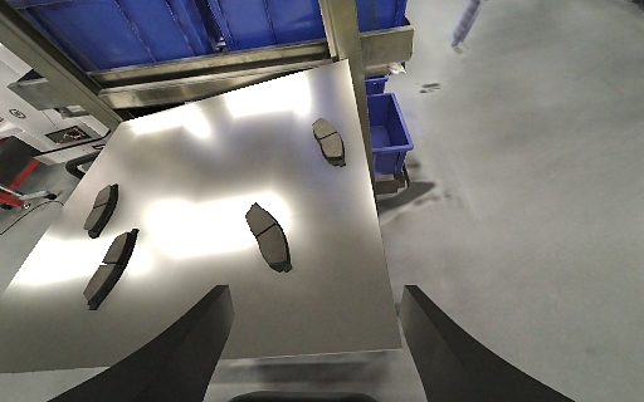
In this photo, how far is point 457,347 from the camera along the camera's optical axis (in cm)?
7.8

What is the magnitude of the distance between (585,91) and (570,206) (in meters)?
0.79

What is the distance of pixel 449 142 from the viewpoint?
131.6 cm

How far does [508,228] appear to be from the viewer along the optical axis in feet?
3.28

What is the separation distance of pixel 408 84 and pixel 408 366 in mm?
1680

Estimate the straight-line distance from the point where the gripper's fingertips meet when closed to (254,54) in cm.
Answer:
58.8

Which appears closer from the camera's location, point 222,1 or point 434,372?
point 434,372

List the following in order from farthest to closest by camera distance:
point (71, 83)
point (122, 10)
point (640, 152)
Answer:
1. point (640, 152)
2. point (71, 83)
3. point (122, 10)

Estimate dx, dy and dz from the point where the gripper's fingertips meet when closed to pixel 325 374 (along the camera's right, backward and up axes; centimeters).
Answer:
(1.4, -76.2, -60.3)

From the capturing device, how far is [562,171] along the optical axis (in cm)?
107.3

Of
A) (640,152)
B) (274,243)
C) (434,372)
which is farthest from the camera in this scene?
(640,152)

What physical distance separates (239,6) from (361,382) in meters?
1.18

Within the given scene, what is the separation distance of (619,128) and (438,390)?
1765 mm

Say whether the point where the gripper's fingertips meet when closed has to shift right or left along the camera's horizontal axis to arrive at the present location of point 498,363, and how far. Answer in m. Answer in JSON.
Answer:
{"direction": "right", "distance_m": 0.057}

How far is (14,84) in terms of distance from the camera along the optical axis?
573 millimetres

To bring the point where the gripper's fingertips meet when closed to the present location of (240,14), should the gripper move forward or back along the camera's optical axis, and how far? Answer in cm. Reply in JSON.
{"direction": "forward", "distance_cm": 42.7}

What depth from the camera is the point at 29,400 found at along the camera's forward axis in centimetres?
111.0

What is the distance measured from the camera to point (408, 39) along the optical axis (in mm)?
524

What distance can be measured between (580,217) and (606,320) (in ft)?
1.28

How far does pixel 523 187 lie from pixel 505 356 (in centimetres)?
72.0

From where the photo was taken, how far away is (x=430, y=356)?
0.09 meters

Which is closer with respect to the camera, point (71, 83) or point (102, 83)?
point (71, 83)

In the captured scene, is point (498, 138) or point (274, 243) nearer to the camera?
point (274, 243)

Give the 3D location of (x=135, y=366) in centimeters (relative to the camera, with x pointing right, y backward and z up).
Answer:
(-5.6, -7.1, -5.0)

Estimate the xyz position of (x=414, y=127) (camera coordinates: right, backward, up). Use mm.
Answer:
(568, -1443, 452)

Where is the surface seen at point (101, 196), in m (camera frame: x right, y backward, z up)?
(-0.412, -0.438, 0.008)

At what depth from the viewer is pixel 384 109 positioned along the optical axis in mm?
1121
